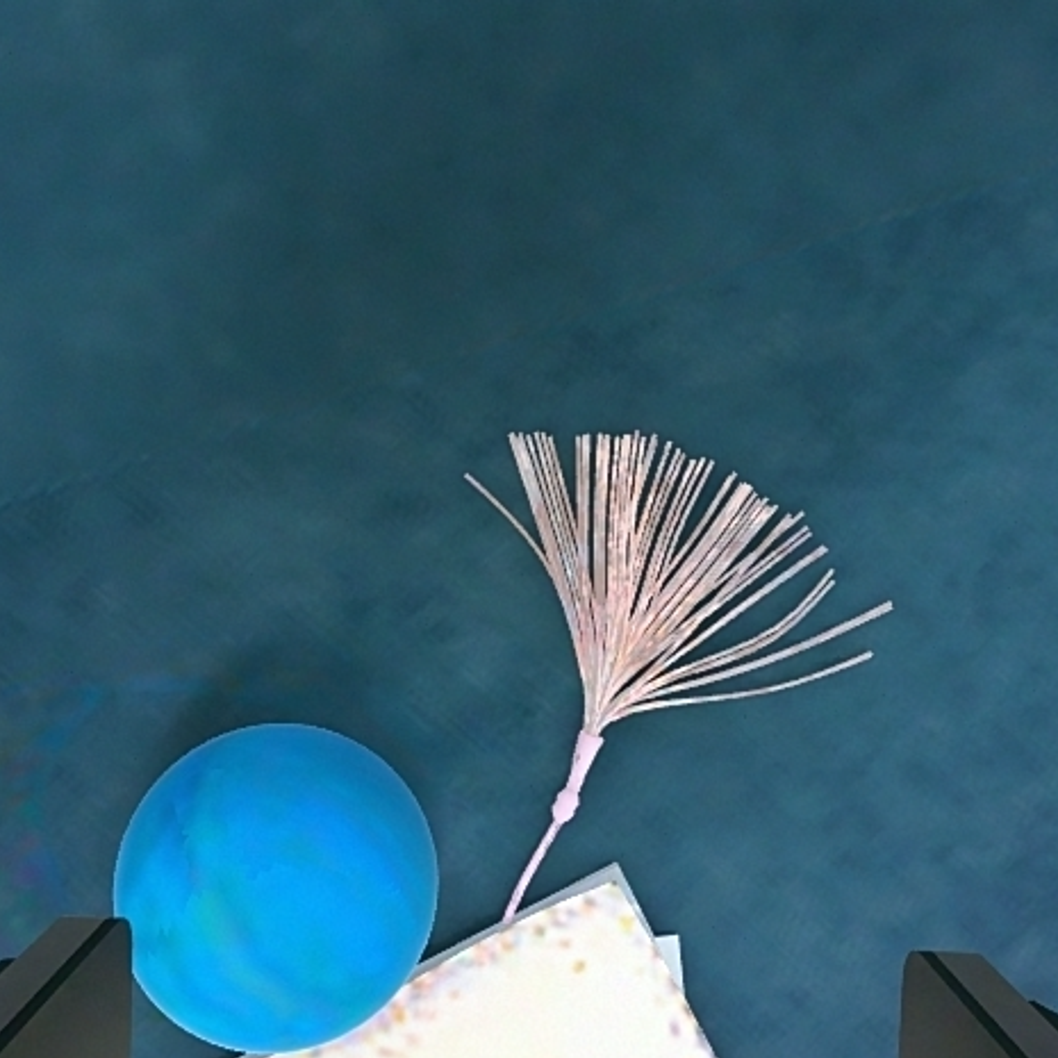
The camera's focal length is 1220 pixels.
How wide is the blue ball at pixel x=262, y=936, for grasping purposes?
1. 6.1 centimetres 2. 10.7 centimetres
1. 6.1 centimetres

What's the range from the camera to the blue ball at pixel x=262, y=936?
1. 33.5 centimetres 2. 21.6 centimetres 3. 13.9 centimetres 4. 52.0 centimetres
2. 21.6 centimetres

